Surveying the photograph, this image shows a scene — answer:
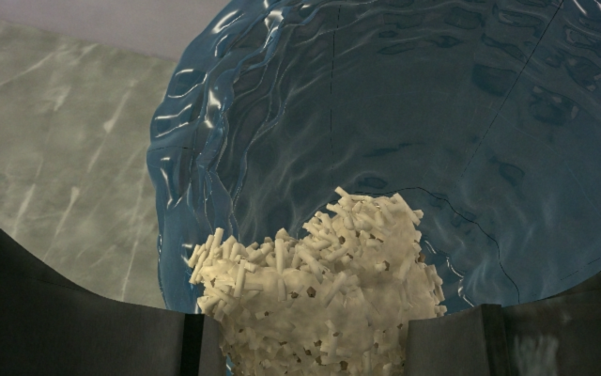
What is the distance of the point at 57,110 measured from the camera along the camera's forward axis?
0.54 metres

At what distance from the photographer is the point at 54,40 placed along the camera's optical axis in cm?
57.3

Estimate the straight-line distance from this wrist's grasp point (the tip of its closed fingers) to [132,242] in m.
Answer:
0.40

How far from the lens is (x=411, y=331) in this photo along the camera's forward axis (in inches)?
3.87

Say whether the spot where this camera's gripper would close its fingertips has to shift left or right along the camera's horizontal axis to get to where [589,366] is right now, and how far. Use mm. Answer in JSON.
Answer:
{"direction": "right", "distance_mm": 21}

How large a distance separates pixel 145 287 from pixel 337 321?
0.39 metres

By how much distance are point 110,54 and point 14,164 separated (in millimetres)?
145

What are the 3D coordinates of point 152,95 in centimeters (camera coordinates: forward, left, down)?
(54.4, 14.5, -9.1)

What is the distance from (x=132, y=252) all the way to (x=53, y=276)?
0.45 meters

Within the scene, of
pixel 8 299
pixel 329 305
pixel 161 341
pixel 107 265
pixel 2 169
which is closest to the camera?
pixel 8 299

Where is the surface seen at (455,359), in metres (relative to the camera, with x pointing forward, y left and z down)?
(0.072, -0.020, 0.022)

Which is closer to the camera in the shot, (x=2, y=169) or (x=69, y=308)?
(x=69, y=308)

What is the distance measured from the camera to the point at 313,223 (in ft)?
0.35

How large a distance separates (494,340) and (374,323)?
40mm

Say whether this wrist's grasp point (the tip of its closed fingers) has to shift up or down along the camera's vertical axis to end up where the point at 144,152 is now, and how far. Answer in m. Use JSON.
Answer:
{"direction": "up", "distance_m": 0.057}

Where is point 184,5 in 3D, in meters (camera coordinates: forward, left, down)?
(0.486, 0.102, -0.160)

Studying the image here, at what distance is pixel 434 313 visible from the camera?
0.10 metres

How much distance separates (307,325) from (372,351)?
0.041 feet

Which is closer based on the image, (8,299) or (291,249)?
(8,299)

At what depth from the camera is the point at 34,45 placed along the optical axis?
57.0 centimetres

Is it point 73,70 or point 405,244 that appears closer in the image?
point 405,244

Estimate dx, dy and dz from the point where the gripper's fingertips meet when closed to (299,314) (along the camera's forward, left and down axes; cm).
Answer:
(-1.1, 0.4, -0.2)

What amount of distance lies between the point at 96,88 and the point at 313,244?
19.82 inches

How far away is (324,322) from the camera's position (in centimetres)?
9.6

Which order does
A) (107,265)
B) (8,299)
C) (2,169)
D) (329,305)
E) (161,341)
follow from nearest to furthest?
(8,299)
(161,341)
(329,305)
(107,265)
(2,169)

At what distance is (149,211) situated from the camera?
0.49 m

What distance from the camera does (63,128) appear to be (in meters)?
0.53
